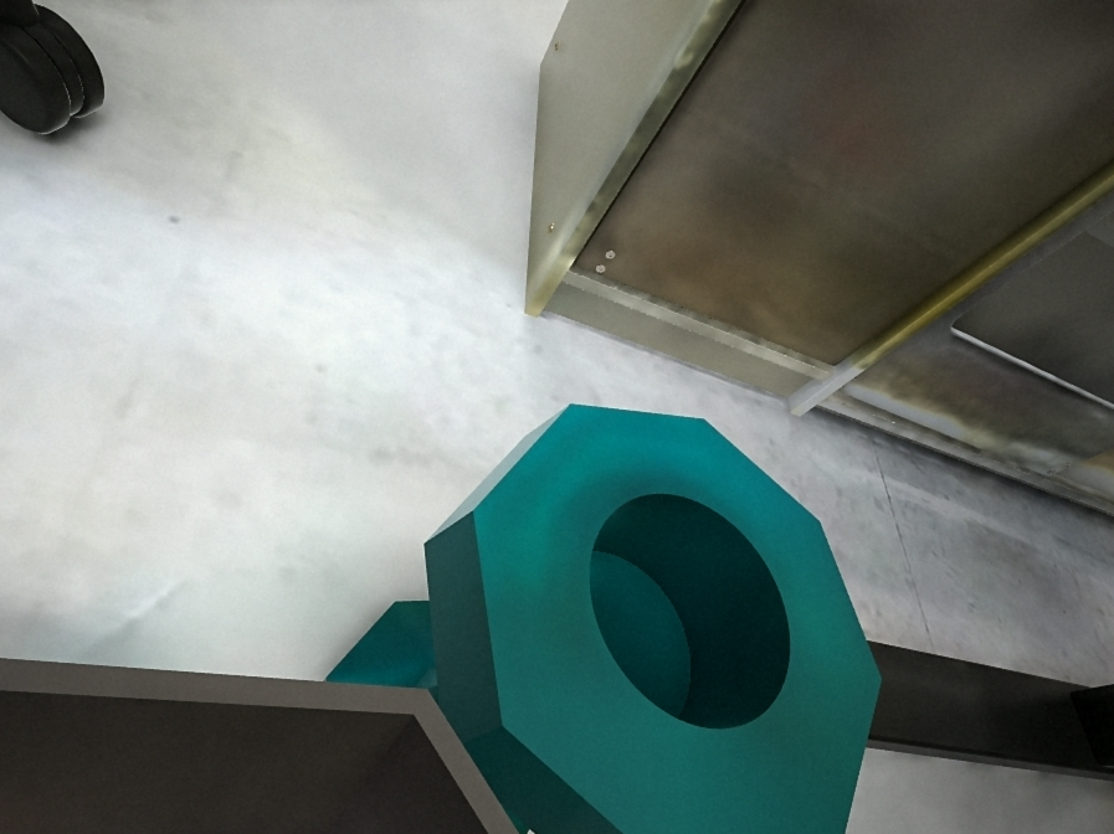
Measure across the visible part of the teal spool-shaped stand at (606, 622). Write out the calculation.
True span: about 12.4 cm
Edges: (459, 506), (849, 816)
Span in the image = sqrt((849 - 459)^2 + (816 - 506)^2) = 498 px
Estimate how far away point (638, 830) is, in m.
0.136
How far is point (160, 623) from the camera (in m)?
0.308
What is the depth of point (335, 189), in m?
0.493
